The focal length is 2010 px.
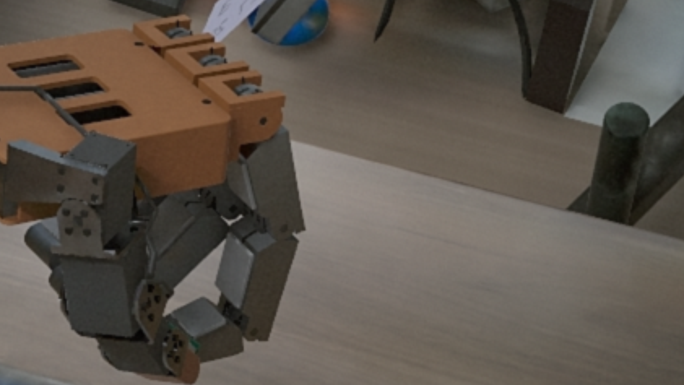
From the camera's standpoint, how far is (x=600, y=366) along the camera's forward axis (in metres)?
1.40

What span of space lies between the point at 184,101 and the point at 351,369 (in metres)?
0.43

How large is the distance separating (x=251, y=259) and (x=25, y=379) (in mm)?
373

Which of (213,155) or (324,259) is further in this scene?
(324,259)

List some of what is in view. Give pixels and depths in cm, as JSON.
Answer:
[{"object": "black carton", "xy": [558, 33], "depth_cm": 170.3}]

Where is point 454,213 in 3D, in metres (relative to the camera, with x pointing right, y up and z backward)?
(0.082, -0.016, -1.476)

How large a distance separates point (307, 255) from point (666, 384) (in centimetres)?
26.9

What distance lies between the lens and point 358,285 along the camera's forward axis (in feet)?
4.70

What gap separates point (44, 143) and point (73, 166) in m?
0.04

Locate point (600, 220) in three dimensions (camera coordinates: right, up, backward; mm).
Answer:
(190, -20, -1479)

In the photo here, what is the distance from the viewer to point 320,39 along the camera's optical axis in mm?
1808

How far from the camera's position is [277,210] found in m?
1.04

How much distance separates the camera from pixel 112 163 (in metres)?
0.91

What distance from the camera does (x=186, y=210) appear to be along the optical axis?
106.9 cm

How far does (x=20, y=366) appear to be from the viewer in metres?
1.38

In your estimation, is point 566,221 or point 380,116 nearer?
point 566,221

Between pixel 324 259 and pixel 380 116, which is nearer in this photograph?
pixel 324 259

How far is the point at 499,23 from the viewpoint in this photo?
183.1 centimetres
